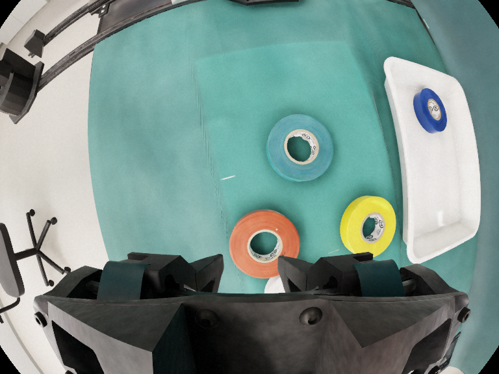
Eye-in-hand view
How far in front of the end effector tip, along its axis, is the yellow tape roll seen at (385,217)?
66 millimeters.
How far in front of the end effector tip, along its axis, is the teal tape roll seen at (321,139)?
65 millimeters.
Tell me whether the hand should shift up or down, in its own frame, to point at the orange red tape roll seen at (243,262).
Down.
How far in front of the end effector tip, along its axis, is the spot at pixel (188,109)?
103 millimeters.
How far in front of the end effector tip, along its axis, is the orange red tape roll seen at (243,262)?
65 millimeters.
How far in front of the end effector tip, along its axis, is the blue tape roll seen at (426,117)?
77 millimeters.
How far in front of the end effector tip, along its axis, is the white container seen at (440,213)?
96 millimeters.
